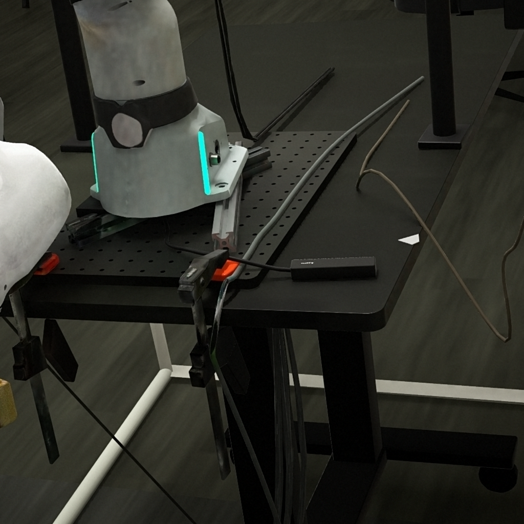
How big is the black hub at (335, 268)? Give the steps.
Actual size: about 9.4 cm
Edges: (290, 270), (376, 267)
Size in the image = sqrt((376 - 290)^2 + (270 - 267)^2) = 86 px
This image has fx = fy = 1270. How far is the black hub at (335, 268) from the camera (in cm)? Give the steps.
Distance = focal length * actual size / size in the image = 1270 * 9.4 / 86 = 138.8 cm
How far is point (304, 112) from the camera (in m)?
1.907
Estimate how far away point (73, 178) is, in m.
1.777
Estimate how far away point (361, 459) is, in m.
2.401
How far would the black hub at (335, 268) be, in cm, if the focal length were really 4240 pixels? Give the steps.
Distance = focal length * actual size / size in the image = 4240 * 9.4 / 86 = 463.4 cm
